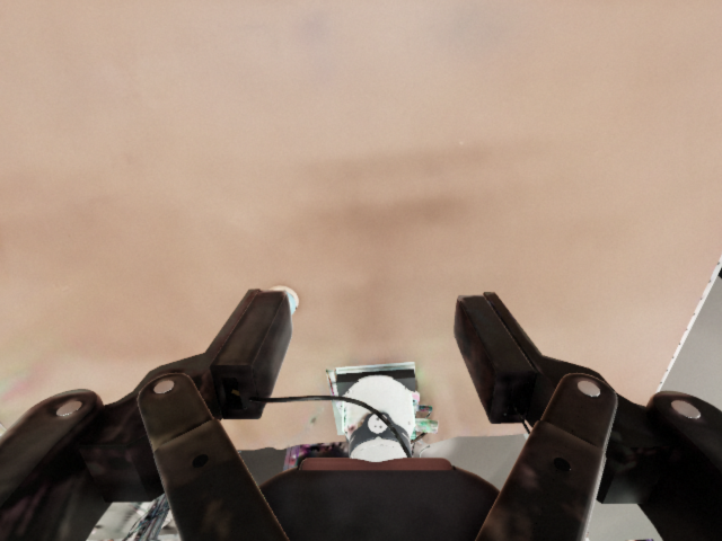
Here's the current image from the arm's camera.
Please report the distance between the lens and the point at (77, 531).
Approximately 7.2 centimetres
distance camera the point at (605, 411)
Approximately 7.3 centimetres
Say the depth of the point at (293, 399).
Approximately 9.2 centimetres
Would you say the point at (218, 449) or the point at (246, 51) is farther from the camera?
The point at (246, 51)
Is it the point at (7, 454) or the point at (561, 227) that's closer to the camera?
The point at (7, 454)
